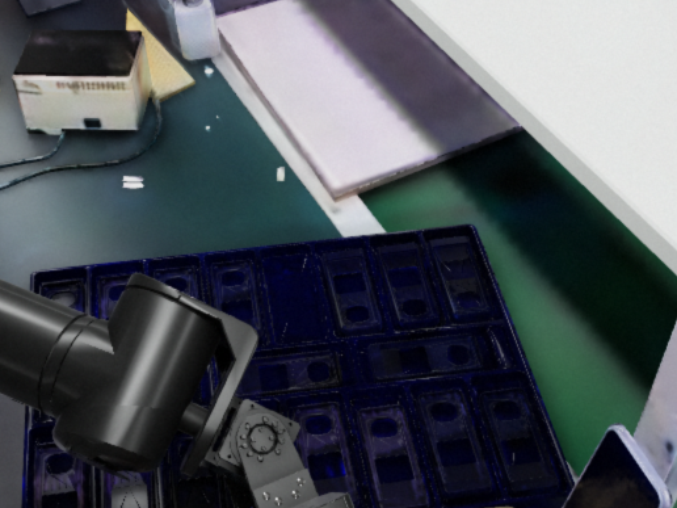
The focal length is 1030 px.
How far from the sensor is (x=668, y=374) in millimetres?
678

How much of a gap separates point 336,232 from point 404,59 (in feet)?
1.00

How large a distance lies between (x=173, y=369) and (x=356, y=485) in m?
0.26

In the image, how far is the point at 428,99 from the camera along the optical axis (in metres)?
1.24

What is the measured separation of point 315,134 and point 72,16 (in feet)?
1.40

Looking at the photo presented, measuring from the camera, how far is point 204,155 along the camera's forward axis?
1.19m

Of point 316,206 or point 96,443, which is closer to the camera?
point 96,443

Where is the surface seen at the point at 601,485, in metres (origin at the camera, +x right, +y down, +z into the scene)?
(0.195, 0.171, 0.772)

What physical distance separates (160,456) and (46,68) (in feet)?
2.05

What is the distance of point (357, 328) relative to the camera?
98.7cm

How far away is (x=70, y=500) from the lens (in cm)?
86.6

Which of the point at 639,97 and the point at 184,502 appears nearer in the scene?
the point at 639,97

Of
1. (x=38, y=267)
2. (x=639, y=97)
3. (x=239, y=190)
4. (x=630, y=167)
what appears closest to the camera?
(x=630, y=167)

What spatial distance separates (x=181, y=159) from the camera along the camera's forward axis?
3.884 ft

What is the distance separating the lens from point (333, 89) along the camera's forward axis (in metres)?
1.25

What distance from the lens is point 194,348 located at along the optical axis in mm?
693

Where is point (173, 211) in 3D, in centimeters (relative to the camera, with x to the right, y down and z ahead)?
(-18.1, -4.6, 112.4)
